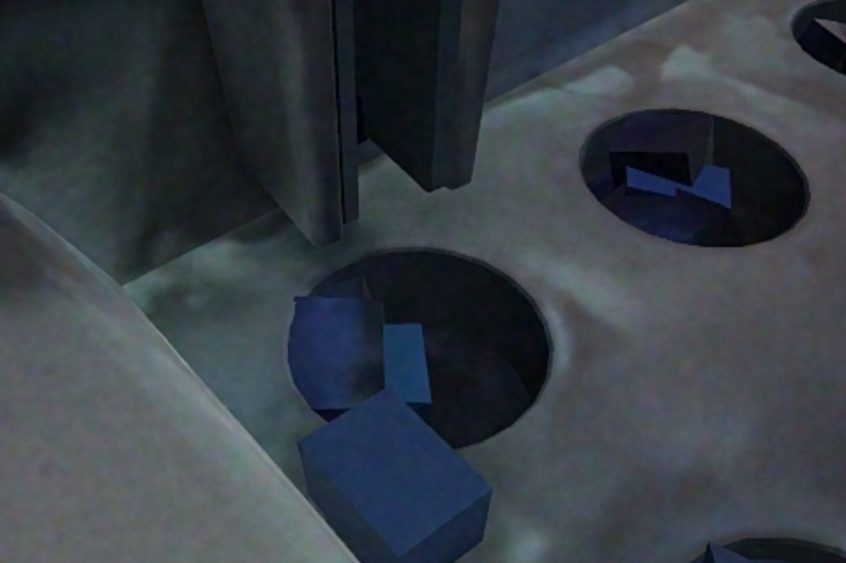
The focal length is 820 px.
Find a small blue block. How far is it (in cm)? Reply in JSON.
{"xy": [431, 491], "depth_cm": 7.8}
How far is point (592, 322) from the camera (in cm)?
10.6
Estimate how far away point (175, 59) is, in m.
0.10
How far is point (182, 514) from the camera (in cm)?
5.4
